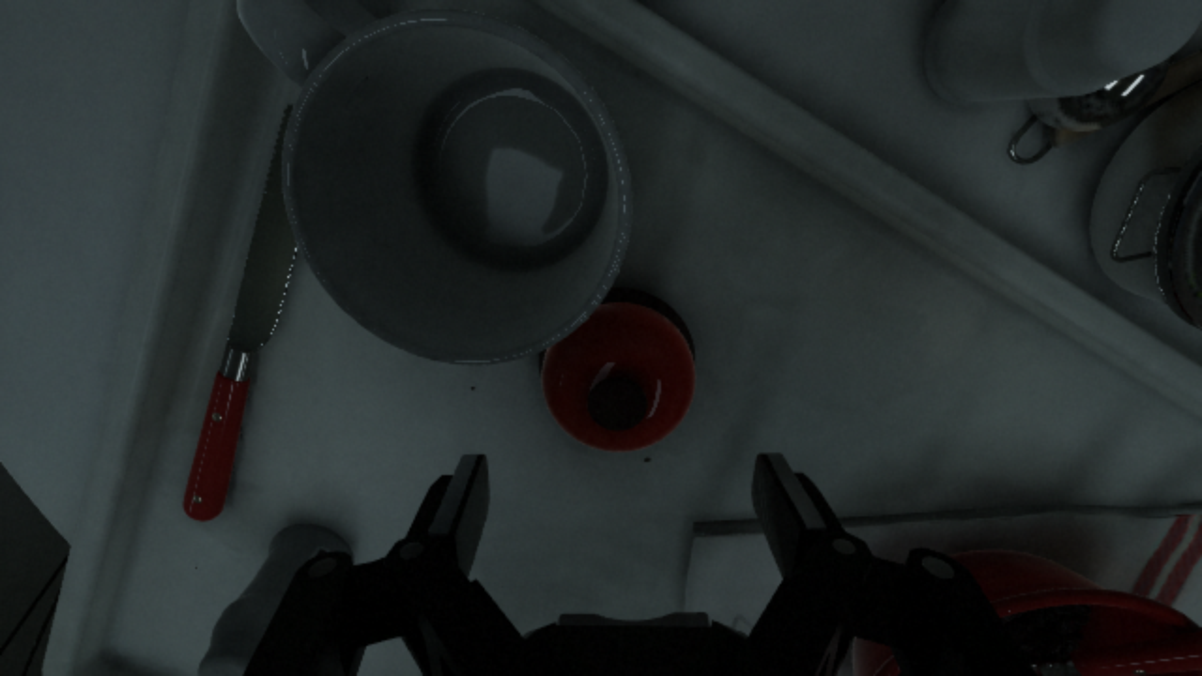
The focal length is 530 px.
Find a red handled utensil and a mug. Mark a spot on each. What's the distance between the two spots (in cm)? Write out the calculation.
Red handled utensil: pixel (260, 293), depth ~ 22.6 cm
Mug: pixel (481, 188), depth ~ 20.5 cm
Difference in the image plane ~ 10.6 cm
Depth difference = 22.6 - 20.5 = 2.1 cm
Straight-line distance = sqrt(difference in the image plane**2 + depth difference**2) = sqrt(10.6**2 + 2.1**2) = 10.8 cm
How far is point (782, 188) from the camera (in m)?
0.21
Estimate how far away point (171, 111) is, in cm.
18.2
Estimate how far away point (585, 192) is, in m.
0.21
